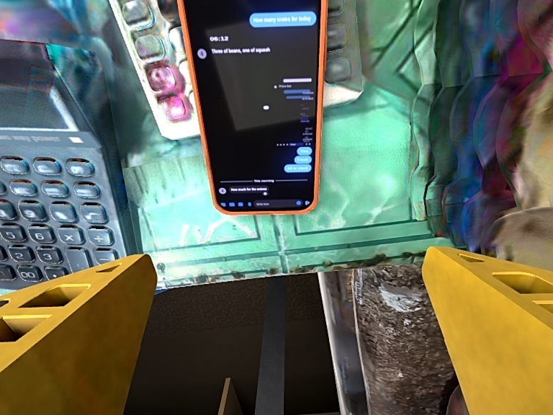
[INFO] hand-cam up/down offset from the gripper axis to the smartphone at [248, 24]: Up by 7.5 centimeters.
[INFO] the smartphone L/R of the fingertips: Left.
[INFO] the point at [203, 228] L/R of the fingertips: Left.
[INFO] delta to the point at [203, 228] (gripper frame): Left by 6.5 centimeters / down by 6.8 centimeters / forward by 9.6 centimeters.
